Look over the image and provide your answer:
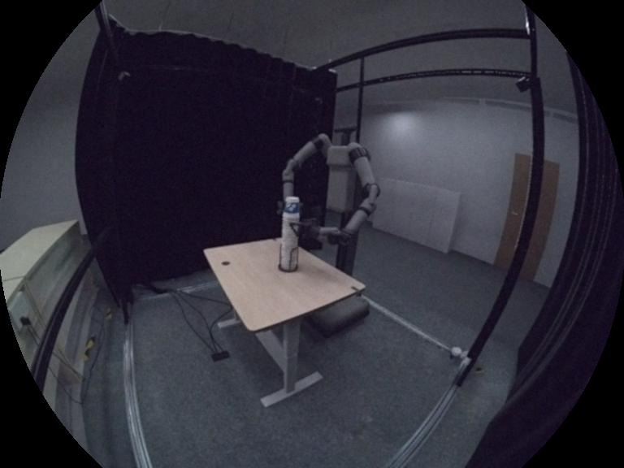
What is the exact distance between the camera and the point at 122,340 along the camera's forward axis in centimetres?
100.4

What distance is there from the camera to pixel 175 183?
66.48 inches

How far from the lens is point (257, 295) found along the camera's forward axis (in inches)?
34.09

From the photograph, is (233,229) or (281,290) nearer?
(281,290)

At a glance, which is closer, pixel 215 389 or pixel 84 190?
pixel 215 389

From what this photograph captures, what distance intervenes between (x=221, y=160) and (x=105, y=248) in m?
1.414

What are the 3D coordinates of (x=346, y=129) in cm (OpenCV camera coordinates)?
(21.4, -64.7, 122.3)

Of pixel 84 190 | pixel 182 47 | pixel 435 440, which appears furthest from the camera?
pixel 182 47

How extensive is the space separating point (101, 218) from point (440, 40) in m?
2.654

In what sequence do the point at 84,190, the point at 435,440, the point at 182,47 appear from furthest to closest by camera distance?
1. the point at 182,47
2. the point at 84,190
3. the point at 435,440

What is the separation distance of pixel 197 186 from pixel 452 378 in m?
2.663

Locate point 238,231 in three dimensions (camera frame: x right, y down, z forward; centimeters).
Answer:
(-82.8, -3.2, 234.0)

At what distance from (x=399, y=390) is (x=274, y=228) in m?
2.219

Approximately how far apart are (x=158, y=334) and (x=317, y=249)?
2.267m

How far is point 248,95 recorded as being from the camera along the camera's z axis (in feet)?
6.259

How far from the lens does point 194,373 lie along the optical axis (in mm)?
982

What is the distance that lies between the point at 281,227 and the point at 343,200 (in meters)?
1.575

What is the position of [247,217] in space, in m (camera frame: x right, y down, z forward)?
(-0.735, -0.189, 2.381)

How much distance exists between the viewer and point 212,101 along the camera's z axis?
1687 mm

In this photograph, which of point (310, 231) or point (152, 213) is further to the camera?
point (152, 213)

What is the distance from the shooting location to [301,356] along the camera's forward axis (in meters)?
1.268

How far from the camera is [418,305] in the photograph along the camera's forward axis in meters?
1.888

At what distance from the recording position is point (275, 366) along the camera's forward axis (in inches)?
45.87
